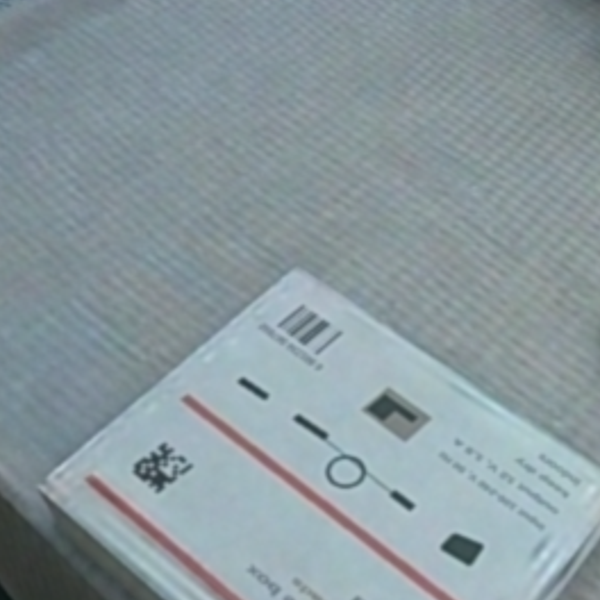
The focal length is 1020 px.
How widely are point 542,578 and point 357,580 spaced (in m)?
0.08

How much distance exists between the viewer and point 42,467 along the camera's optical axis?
51.9 cm

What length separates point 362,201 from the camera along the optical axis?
0.62 m

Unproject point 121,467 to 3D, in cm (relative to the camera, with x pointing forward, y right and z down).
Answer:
(46.4, -7.7, 7.3)

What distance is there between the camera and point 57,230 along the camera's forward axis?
2.031 feet

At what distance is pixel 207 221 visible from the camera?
0.62 m

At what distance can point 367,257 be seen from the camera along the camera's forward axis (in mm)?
589

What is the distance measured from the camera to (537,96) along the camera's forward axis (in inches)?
26.32

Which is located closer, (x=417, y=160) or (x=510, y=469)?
(x=510, y=469)

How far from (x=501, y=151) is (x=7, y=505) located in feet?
1.16

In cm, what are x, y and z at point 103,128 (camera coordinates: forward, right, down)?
(67.7, -12.5, -11.1)

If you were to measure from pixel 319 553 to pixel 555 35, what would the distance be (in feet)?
1.45

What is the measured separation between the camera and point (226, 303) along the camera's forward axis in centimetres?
57.4

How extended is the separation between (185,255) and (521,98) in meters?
0.25

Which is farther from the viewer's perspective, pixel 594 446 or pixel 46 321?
pixel 46 321

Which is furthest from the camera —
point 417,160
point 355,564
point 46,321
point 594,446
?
point 417,160

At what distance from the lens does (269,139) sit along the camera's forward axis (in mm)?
660
